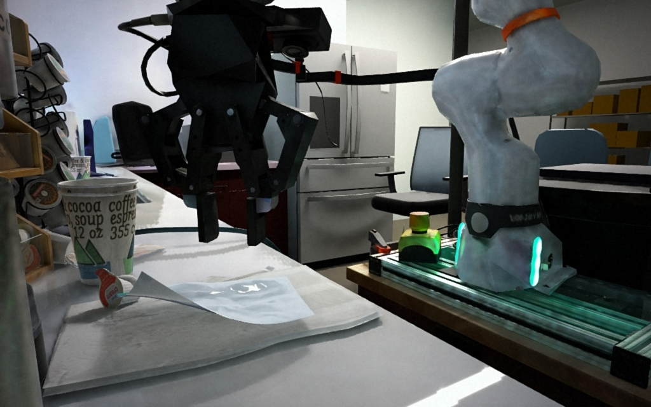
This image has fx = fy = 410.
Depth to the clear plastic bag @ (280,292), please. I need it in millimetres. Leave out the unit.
422

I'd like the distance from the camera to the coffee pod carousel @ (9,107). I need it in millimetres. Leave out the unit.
638

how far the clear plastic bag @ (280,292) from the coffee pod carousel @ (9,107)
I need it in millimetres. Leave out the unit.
551

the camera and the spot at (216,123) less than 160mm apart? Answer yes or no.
No

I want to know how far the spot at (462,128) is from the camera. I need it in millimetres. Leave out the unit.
689

